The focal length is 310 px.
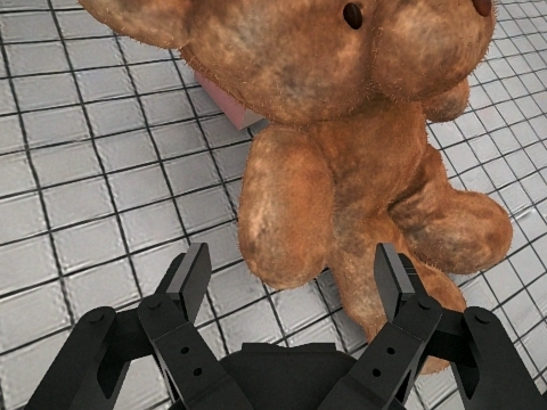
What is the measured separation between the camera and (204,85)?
0.337m

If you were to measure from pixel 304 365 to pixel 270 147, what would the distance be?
0.435 feet

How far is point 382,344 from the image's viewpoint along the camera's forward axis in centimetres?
9.2

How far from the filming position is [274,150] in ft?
0.636

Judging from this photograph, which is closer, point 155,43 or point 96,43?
point 155,43

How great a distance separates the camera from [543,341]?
12.66 inches

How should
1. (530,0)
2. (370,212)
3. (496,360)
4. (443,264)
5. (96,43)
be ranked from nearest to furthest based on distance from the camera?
(496,360)
(370,212)
(443,264)
(96,43)
(530,0)

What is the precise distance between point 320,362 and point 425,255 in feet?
0.771

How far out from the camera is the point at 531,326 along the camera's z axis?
325 mm

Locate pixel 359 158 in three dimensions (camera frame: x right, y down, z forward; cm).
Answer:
(5.7, -3.0, 20.0)

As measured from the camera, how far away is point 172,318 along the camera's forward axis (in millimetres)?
113

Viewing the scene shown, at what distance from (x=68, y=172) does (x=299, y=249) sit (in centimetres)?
22.0

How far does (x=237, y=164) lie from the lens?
0.319 meters

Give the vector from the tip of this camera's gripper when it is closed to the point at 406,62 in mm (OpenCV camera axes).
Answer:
(53, -92, -22)

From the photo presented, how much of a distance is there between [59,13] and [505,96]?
593 millimetres

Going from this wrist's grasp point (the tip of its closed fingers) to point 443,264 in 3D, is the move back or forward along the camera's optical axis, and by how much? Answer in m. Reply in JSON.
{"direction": "forward", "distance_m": 0.116}

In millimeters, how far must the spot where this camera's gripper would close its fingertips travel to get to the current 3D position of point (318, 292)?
141

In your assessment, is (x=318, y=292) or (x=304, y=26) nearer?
(x=304, y=26)

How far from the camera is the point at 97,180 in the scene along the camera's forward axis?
285mm

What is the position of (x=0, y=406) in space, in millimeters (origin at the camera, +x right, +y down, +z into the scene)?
(-178, 132, 220)

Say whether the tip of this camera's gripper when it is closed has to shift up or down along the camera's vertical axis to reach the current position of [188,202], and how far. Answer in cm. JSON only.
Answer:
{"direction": "up", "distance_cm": 2.7}

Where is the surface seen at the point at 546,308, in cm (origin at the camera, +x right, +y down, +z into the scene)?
(31.9, 12.0, 33.8)

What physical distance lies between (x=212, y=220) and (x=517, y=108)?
0.494 meters

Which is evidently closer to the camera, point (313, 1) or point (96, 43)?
point (313, 1)

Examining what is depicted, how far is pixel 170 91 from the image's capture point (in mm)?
332

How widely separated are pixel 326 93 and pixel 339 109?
0.015m

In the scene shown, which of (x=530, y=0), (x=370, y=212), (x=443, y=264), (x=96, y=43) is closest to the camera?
(x=370, y=212)
